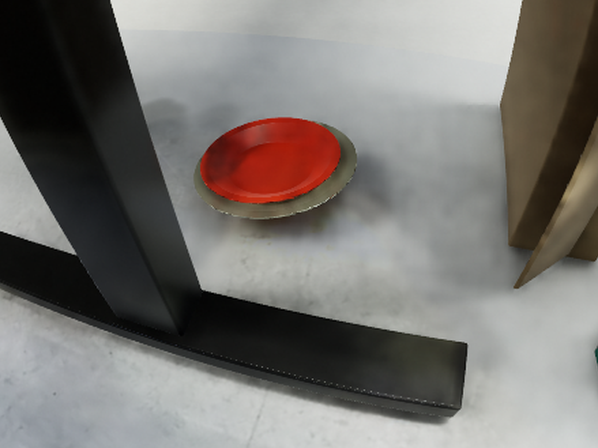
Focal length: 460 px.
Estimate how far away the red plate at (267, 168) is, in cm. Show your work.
Physical size ≈ 17.7 cm
Opposite edges: (201, 174), (339, 146)
Apparent size = √((339 − 201)² + (174 − 146)²) = 141 px
Depth = focal length × physical size / apparent size = 460 × 17.7 / 141 = 57.7 cm
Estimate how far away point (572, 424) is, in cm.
32.1
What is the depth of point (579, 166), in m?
0.31
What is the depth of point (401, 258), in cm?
50.0
